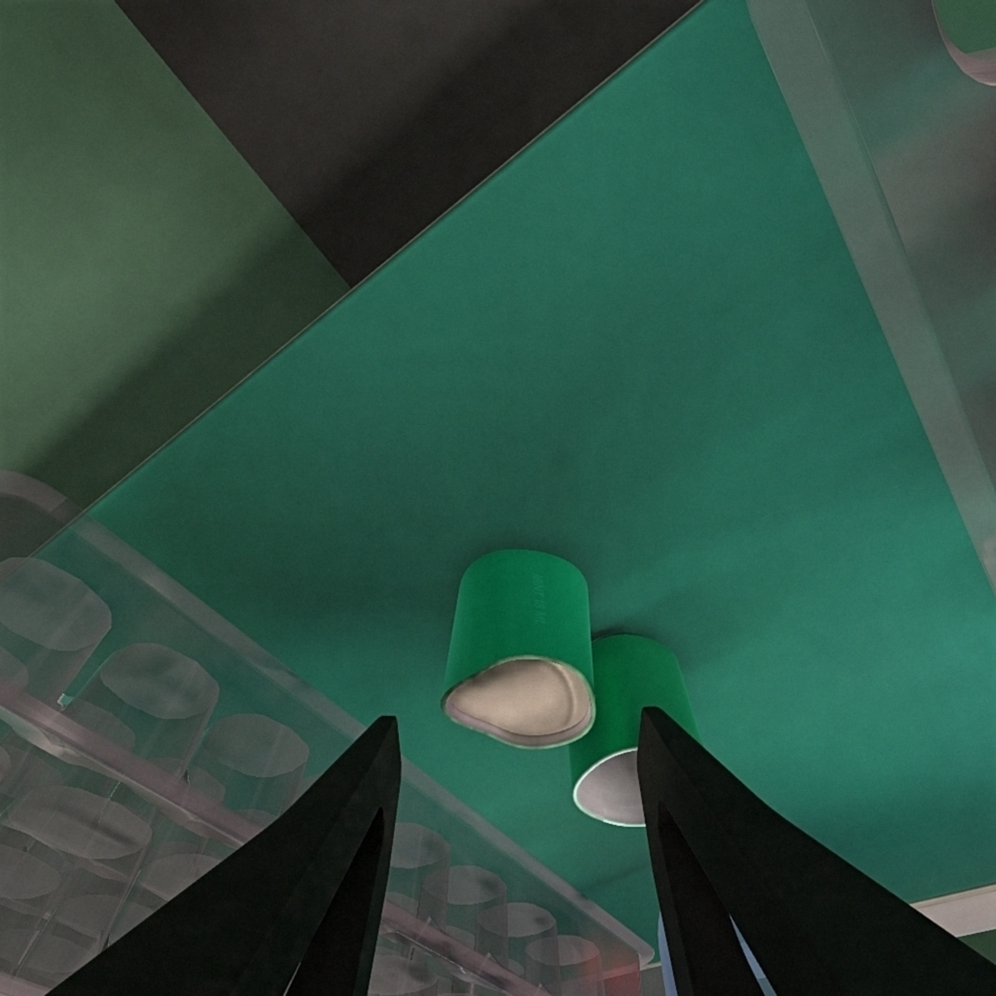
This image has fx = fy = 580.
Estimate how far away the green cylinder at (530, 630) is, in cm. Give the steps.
Actual size ≈ 4.1 cm
Edge pixels: (512, 745), (543, 552)
Size in pixels = √((543 − 512)² + (745 − 552)²) = 195 px
Distance from the camera = focal length × actual size / size in pixels = 580 × 4.1 / 195 = 12.2 cm
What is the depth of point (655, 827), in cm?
9.3
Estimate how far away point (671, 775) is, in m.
0.084
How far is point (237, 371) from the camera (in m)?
0.908
